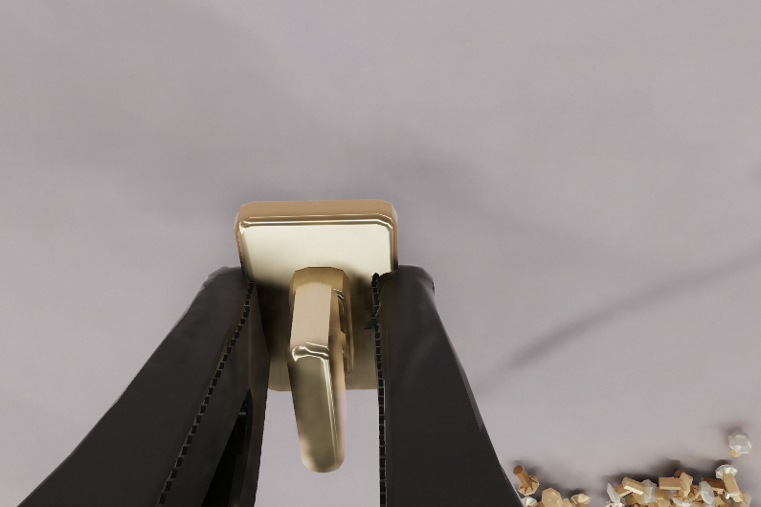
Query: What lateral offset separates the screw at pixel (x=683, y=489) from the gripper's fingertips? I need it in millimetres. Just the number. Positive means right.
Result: 63
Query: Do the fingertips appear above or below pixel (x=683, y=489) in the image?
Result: above
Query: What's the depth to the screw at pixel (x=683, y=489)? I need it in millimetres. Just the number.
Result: 154
